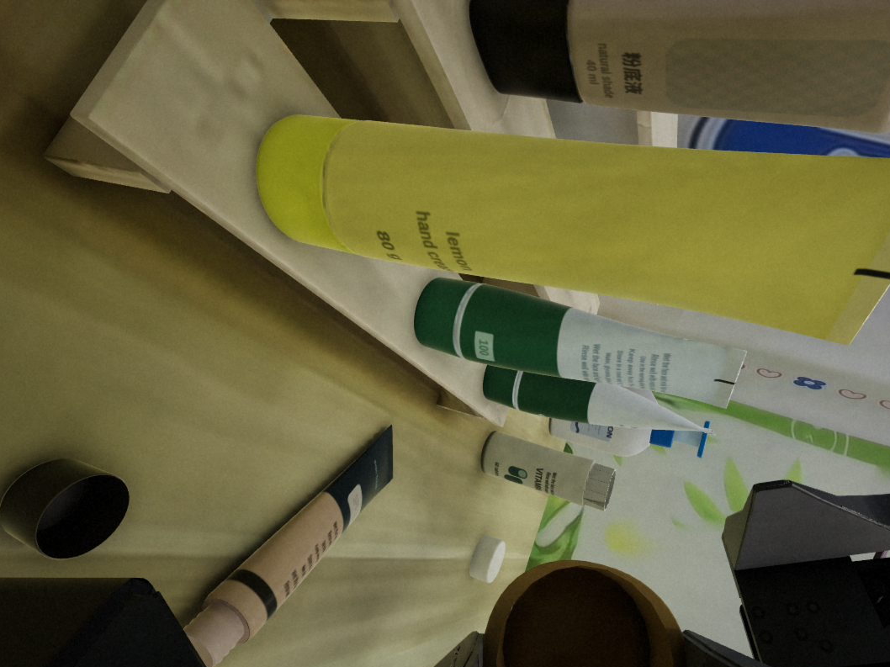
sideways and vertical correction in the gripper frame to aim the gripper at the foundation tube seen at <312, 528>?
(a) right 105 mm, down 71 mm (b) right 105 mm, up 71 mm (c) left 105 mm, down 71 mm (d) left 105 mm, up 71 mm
c
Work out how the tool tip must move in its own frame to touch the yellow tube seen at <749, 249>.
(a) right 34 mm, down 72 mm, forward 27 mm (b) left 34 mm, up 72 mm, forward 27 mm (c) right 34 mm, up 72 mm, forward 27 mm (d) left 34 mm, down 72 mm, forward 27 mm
c
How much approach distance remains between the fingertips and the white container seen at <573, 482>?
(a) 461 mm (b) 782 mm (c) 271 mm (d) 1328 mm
c
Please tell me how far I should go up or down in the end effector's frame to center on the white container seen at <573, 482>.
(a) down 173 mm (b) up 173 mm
a
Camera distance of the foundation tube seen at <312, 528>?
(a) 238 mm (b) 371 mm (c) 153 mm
a
